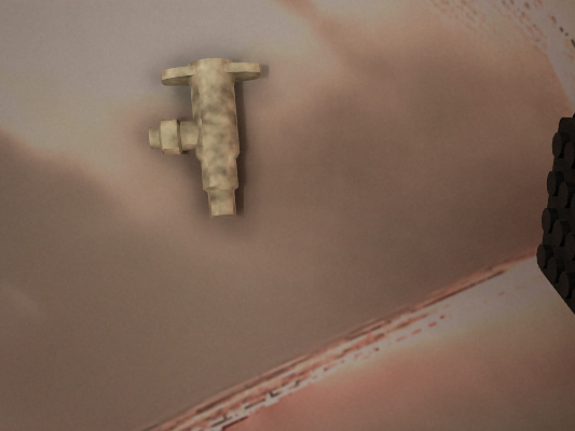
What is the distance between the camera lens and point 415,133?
269 mm

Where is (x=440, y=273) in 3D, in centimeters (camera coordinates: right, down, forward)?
(5.0, 1.9, 26.3)

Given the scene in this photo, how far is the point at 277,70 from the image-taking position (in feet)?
0.884

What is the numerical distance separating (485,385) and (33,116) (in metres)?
0.171

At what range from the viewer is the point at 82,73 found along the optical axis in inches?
10.52

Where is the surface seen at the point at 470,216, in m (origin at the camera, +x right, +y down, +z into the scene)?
(0.061, 0.000, 0.266)

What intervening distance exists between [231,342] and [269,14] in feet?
0.360

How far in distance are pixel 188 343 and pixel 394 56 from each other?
0.117 metres

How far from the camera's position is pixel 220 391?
0.256m

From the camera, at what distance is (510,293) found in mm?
263

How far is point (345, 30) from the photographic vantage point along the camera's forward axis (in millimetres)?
272

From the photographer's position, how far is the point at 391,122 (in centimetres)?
26.9

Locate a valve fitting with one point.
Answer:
(221, 122)

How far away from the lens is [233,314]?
0.259 meters

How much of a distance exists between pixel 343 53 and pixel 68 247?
11.1 centimetres
